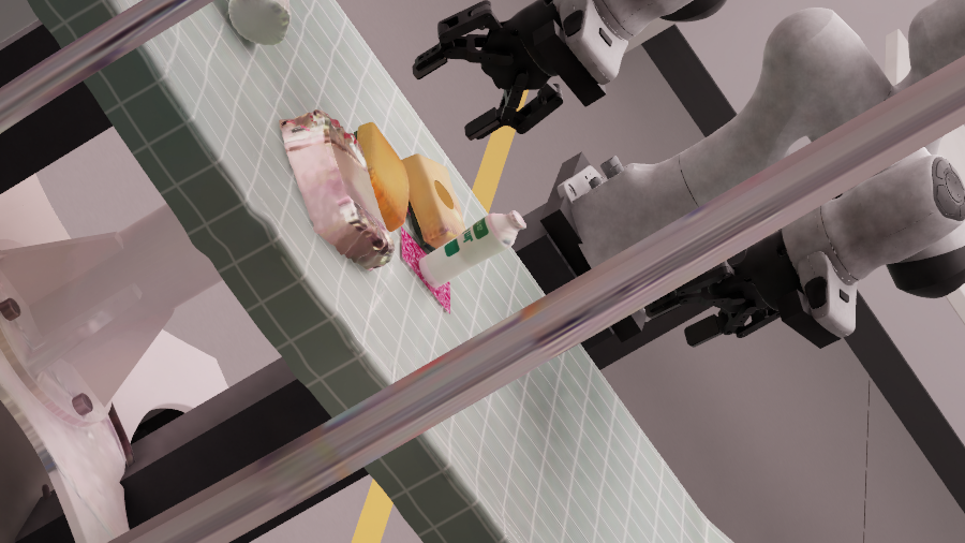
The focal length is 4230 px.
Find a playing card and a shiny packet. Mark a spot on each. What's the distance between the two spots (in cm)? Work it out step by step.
Playing card: at (409, 248), depth: about 431.1 cm
Shiny packet: at (344, 195), depth: about 411.9 cm
Gap across the image: about 8.0 cm
Depth gap = 431.1 - 411.9 = 19.2 cm
Distance = sqrt(gap across the image^2 + depth gap^2) = sqrt(8.0^2 + 19.2^2) = 20.8 cm
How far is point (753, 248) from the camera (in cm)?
431.6
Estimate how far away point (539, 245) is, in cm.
475.6
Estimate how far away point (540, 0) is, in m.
4.20
